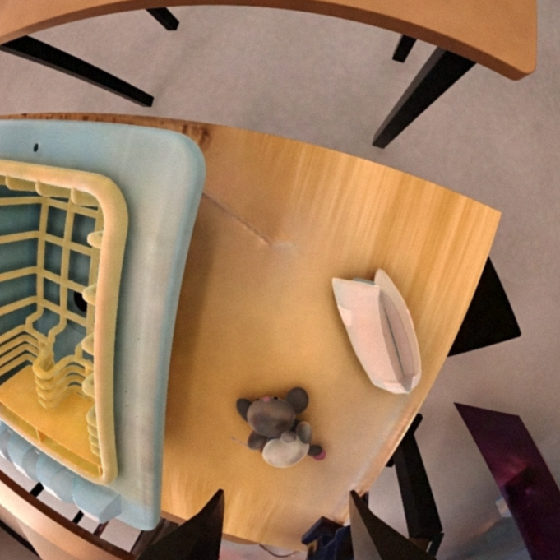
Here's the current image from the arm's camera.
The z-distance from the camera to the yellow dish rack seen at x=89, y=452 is 150 millimeters.
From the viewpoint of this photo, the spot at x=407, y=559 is 84 millimeters away.
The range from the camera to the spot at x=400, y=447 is 897 millimeters.
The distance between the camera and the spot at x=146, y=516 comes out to 165 millimeters.
